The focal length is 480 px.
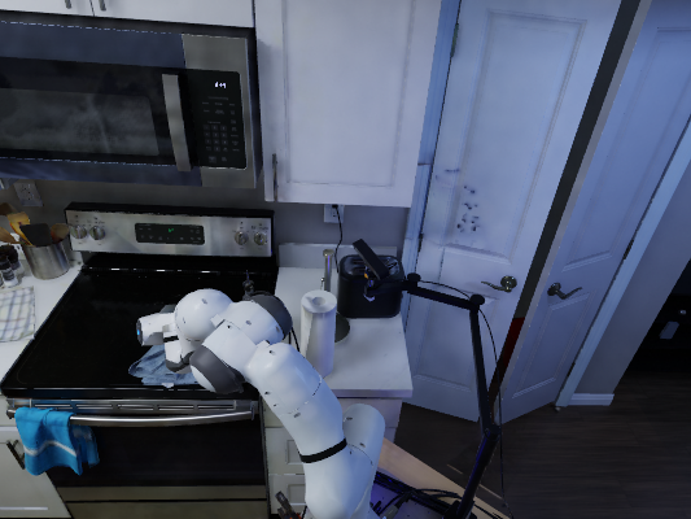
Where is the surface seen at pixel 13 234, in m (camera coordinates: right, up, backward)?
(-1.279, 0.097, -1.893)

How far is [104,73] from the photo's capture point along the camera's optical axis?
117.9 centimetres

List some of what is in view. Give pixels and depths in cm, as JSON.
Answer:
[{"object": "spice jar", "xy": [12, 258], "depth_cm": 179.3}, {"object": "oven door", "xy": [173, 458], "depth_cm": 168.6}, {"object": "steel utensil holder", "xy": [40, 262], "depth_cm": 180.4}, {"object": "paper towel roll", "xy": [316, 339], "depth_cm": 141.8}, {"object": "white checkered cloth", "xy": [18, 312], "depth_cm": 169.5}, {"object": "bright blue towel", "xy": [68, 444], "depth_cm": 150.5}]

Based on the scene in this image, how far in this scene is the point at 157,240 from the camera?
178.7 cm

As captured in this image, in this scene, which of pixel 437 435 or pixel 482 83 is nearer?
pixel 482 83

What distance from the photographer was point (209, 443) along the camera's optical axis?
64.52 inches

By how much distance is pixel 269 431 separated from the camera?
163.0 centimetres

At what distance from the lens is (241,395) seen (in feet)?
4.87

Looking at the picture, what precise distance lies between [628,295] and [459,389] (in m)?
0.91

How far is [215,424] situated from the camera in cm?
158.1

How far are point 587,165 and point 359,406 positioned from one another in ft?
3.77

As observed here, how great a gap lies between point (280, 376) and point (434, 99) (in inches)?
45.02

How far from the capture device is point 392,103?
1301 millimetres

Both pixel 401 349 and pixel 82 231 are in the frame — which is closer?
pixel 401 349

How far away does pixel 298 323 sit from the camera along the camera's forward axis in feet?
5.64

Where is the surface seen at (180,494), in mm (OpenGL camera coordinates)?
(-619, -888, -1822)

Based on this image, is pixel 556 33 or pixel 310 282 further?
pixel 310 282

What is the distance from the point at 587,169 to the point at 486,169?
335 millimetres
